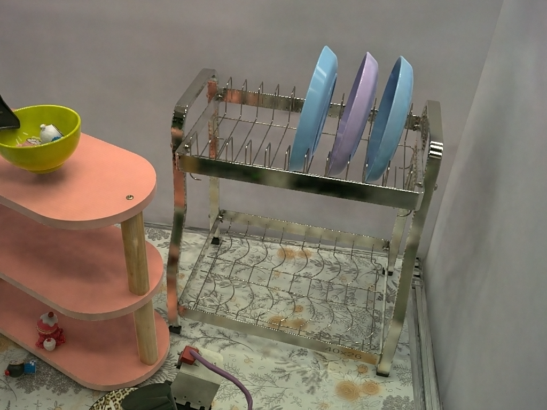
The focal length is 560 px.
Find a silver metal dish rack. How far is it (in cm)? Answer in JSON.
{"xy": [405, 195], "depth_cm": 77.9}
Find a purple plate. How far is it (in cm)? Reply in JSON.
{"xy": [350, 143], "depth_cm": 78.8}
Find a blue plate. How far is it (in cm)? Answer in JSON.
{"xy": [390, 112], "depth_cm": 76.0}
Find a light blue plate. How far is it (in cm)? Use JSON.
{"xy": [314, 113], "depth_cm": 77.6}
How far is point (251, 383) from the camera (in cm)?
94.6
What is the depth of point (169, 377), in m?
0.94
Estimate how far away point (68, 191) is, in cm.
74.4
